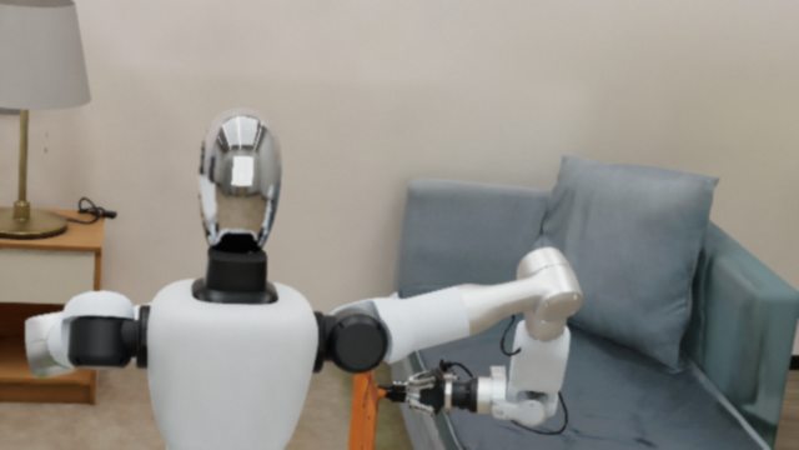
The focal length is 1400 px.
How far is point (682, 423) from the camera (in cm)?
319.7
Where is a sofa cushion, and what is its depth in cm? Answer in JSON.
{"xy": [629, 258], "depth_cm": 362.5}
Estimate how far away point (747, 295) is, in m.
3.354
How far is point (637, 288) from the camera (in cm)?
360.0
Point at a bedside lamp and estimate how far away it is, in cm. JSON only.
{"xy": [48, 29], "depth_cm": 345.2}
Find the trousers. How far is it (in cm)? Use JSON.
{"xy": [370, 398], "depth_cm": 274.3}
